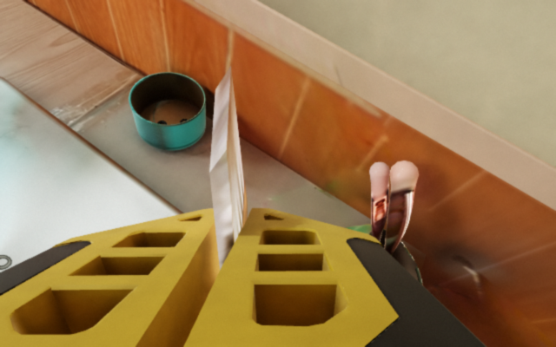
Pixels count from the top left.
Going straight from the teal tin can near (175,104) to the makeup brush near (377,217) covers eleven inches.
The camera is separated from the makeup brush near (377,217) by ten inches.
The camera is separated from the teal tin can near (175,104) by sixteen inches.
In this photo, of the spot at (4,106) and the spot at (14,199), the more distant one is the spot at (4,106).
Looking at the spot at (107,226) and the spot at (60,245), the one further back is the spot at (107,226).
